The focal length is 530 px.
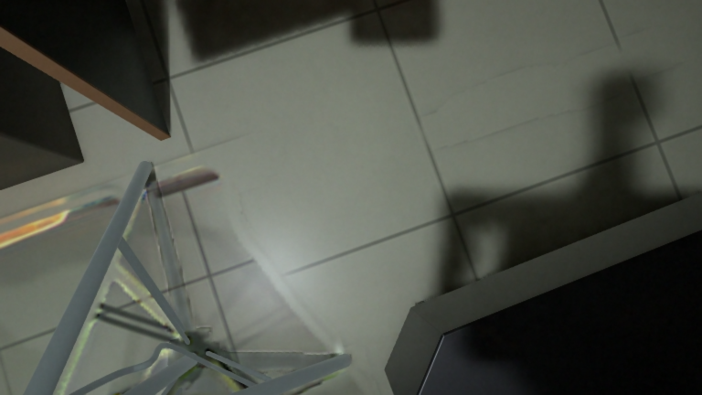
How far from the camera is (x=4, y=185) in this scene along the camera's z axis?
719 mm

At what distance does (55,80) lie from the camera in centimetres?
73.8

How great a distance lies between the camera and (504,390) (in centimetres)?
48.6

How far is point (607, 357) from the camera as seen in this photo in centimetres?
49.2

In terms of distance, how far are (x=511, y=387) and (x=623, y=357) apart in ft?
0.358

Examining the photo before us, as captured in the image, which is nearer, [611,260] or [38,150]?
[611,260]

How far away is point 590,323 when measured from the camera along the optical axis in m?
0.494

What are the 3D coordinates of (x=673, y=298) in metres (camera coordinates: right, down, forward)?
(0.303, 0.095, 0.498)

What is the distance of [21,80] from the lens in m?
0.642

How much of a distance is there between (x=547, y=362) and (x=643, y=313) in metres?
0.103

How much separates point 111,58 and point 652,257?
60.7 cm

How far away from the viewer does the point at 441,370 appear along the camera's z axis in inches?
19.15

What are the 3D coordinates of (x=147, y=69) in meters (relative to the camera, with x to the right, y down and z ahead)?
(-0.290, -0.182, 0.755)

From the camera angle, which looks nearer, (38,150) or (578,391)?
(578,391)

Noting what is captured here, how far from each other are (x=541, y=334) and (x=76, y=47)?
0.516 metres

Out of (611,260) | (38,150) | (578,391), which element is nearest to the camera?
(578,391)

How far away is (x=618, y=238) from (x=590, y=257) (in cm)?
7.5

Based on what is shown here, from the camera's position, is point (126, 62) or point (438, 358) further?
point (126, 62)

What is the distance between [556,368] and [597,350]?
0.042m

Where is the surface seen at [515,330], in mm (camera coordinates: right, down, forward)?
(153, 123, 492)

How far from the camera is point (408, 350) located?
1.967 feet

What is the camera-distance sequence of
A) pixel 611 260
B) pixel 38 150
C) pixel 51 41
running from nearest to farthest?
pixel 51 41 → pixel 611 260 → pixel 38 150

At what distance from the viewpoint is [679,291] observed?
0.499m
